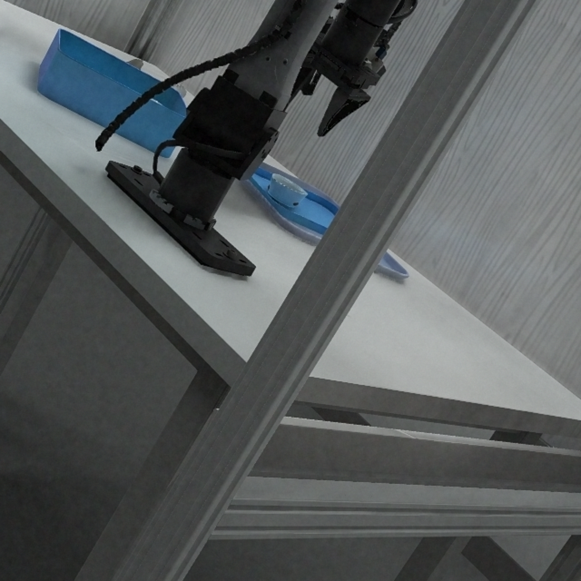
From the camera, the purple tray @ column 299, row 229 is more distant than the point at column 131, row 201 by 0.3 m.
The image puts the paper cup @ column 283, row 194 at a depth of 1.5 m.
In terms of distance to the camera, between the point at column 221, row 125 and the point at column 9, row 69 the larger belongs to the point at column 9, row 69.
